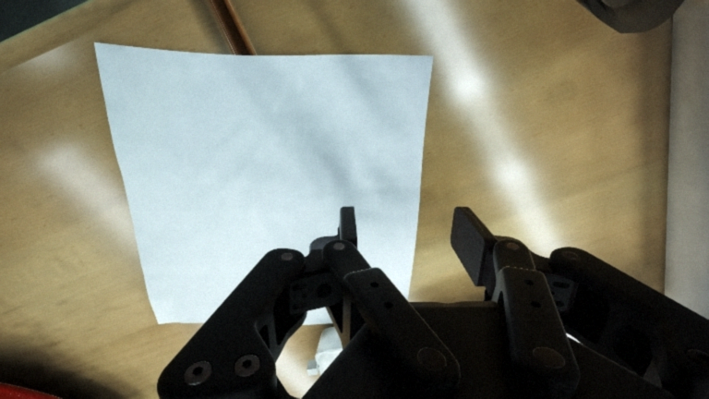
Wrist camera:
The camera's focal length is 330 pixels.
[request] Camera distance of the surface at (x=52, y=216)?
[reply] 185 mm, roughly.
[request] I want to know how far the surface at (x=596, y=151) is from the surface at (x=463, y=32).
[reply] Approximately 102 mm.
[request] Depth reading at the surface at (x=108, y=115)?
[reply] Roughly 165 mm.
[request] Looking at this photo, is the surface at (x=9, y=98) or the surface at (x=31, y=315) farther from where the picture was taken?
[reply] Looks like the surface at (x=31, y=315).
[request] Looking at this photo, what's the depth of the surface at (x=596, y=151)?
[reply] The depth is 185 mm.
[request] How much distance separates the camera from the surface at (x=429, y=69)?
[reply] About 163 mm.
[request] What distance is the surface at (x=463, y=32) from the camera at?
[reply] I'd estimate 158 mm.
